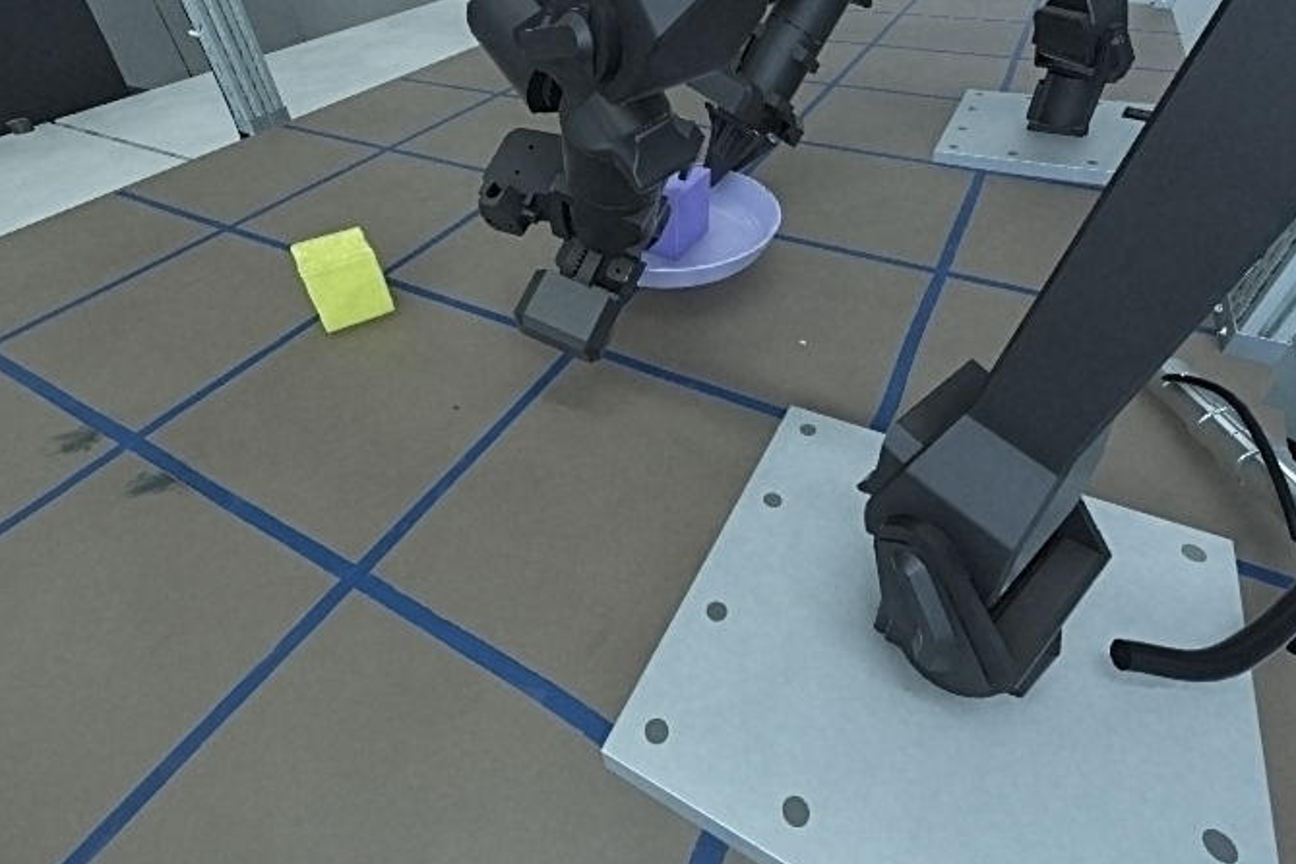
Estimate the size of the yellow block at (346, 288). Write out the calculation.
True size ≈ 8.2 cm
Edges: (327, 235), (359, 323)
Size in the image = sqrt((359 - 327)^2 + (323 - 235)^2) = 94 px
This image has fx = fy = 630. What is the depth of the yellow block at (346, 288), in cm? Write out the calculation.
Depth = focal length * true size / size in the image = 630 * 8.2 / 94 = 55.0 cm
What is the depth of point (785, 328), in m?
0.536
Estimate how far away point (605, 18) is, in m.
0.247
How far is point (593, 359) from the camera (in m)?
0.413
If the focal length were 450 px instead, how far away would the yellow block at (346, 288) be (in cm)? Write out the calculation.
Depth = focal length * true size / size in the image = 450 * 8.2 / 94 = 39.3 cm
